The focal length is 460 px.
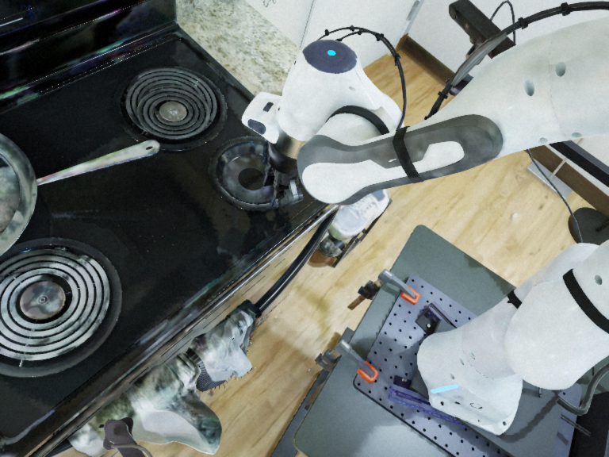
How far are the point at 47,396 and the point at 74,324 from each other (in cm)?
10.6

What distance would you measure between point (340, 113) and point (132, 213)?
17.69 inches

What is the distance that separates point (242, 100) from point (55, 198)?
1.444ft

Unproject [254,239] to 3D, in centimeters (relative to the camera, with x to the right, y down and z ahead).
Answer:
(-9.4, 2.0, 88.0)

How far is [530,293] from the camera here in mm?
667

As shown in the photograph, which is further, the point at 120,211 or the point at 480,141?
the point at 120,211

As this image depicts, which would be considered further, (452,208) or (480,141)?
(452,208)

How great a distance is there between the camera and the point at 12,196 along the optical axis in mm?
749

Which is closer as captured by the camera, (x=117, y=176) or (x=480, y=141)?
(x=480, y=141)

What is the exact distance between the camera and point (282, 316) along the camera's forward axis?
178.3cm

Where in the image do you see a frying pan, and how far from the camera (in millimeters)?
(114, 158), 780 millimeters

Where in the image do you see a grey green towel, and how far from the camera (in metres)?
(182,416), 0.808 metres

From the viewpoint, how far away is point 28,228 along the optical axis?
2.579 ft

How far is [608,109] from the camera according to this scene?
16.27 inches

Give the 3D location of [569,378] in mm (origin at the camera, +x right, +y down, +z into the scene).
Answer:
(334, 188, 582)

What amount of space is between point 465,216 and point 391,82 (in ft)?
2.925

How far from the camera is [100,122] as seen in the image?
0.922m

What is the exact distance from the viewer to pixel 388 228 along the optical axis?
2.108 metres

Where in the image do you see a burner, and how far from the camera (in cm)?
(37, 300), 72.2 cm

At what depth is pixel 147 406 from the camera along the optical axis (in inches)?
29.63
